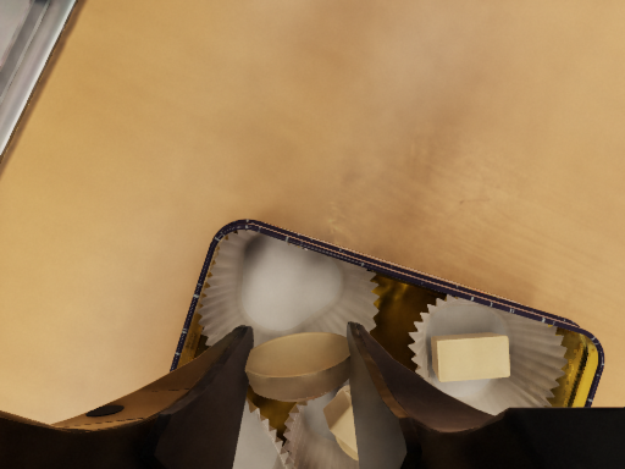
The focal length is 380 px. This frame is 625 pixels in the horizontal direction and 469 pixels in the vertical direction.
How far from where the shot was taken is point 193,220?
0.653ft

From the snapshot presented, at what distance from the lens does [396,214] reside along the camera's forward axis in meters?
0.206

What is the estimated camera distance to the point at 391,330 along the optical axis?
0.669 feet

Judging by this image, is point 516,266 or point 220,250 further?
point 516,266

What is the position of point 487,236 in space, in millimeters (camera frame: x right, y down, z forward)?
(96, 1, 210)

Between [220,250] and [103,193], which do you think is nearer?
[220,250]

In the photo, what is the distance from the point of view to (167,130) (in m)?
0.196

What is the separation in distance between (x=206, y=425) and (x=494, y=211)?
182 millimetres

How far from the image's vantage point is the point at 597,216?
0.701ft

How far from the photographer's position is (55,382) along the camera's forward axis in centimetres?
19.8

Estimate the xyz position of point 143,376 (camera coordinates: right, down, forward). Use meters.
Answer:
(-0.089, 0.075, 0.201)

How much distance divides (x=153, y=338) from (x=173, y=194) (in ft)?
0.251

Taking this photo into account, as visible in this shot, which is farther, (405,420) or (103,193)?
(103,193)

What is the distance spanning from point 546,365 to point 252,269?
0.500 feet

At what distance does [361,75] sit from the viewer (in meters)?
0.201

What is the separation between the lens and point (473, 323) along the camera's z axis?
20.6 centimetres

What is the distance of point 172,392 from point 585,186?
23.2 cm
